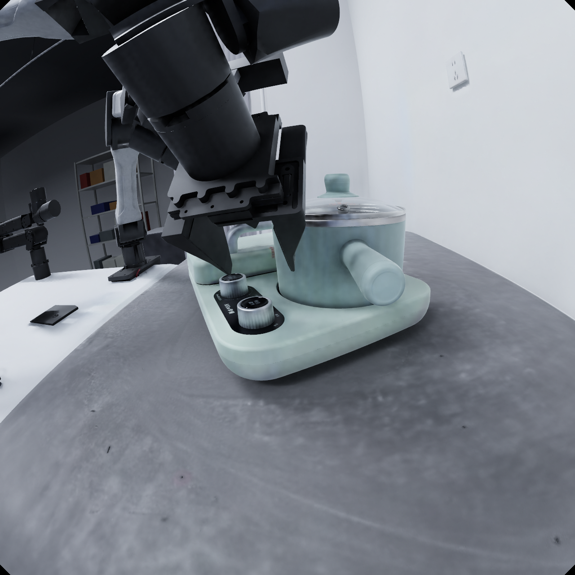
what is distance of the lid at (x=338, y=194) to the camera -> 28.7 centimeters
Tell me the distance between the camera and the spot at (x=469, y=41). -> 35.2 centimeters
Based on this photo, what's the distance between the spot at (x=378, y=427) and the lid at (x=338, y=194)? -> 23.5 centimeters
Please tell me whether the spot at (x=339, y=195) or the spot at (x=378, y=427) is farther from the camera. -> The spot at (x=339, y=195)
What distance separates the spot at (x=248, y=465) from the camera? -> 16.6 centimeters
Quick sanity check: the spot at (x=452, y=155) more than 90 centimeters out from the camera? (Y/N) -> N
